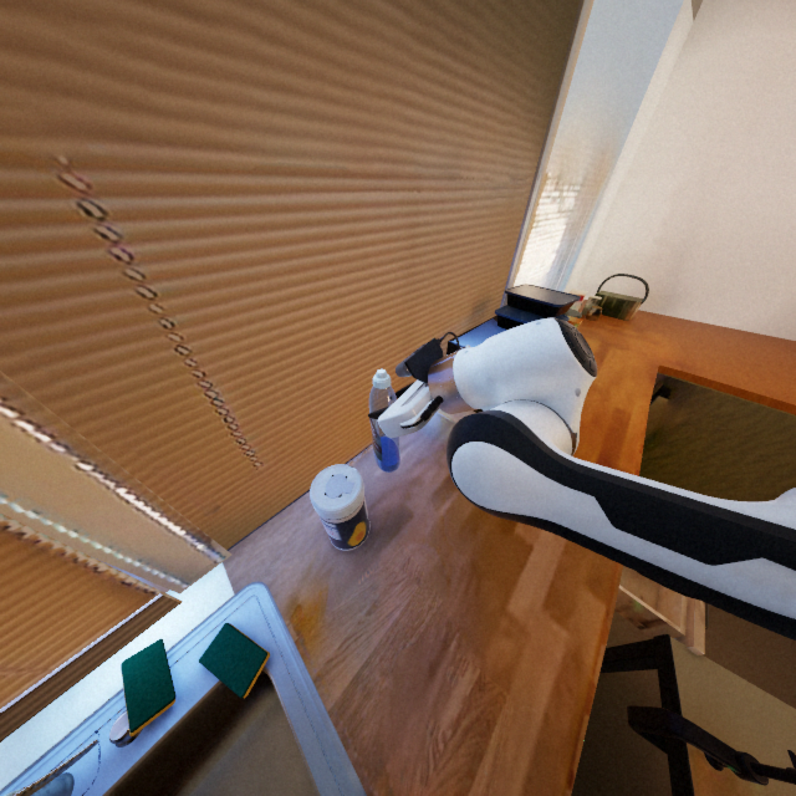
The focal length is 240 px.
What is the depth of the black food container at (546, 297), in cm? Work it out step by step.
True size ~ 23.1 cm
Opposite edges: (505, 292), (569, 308)
Size in pixels = sqrt((569 - 505)**2 + (308 - 292)**2) = 66 px
Depth = focal length * true size / size in pixels = 240 * 23.1 / 66 = 84.0 cm
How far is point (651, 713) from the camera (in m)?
0.463
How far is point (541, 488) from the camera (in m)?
0.186
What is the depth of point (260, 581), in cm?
52.9
